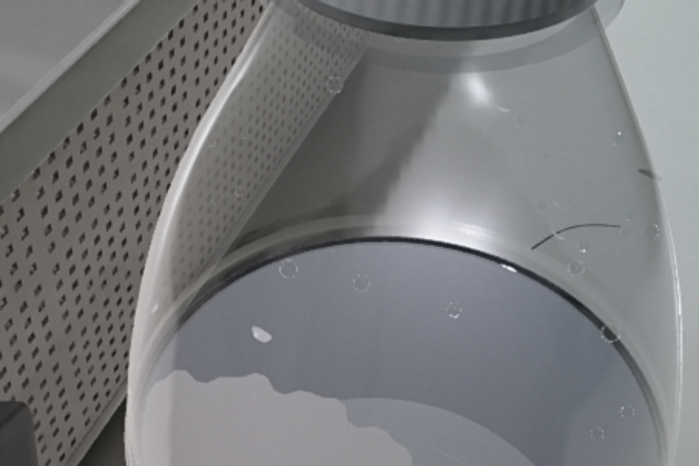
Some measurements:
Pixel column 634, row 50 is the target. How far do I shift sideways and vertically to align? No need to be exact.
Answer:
right by 13 centimetres / up by 1 centimetre
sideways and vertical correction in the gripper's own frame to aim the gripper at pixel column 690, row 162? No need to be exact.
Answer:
right by 14 centimetres / down by 2 centimetres
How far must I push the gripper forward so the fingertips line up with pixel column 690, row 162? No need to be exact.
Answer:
27 centimetres
